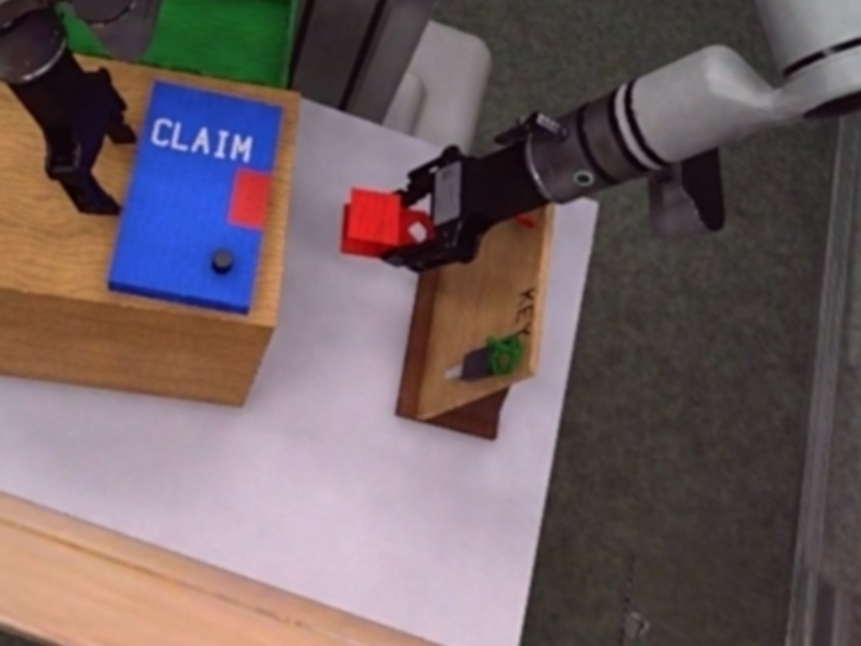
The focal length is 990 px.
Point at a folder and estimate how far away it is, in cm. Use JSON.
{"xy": [216, 155], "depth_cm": 76.4}
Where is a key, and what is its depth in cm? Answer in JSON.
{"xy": [474, 371], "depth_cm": 84.3}
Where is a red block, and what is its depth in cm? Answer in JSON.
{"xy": [369, 210], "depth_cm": 76.3}
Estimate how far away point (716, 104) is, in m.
0.564
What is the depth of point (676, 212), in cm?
66.8
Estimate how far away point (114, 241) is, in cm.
74.1
